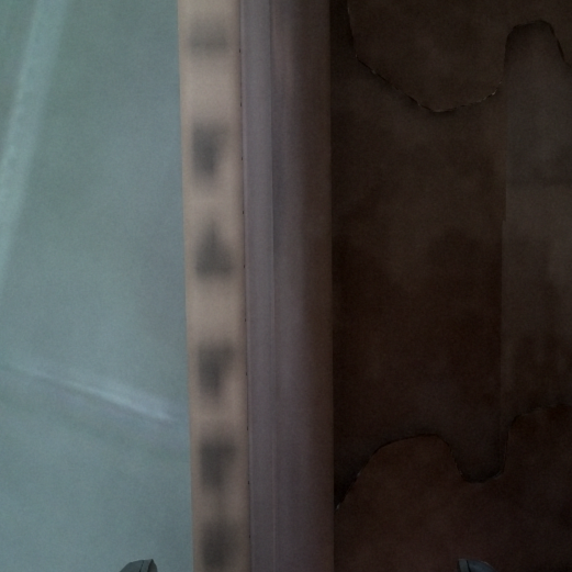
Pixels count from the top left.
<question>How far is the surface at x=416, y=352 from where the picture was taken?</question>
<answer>About 0.225m</answer>
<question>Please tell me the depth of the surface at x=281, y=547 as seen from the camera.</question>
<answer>About 0.095m</answer>
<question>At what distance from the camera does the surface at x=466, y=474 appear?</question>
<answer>About 0.227m</answer>
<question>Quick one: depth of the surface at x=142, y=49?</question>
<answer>About 0.230m</answer>
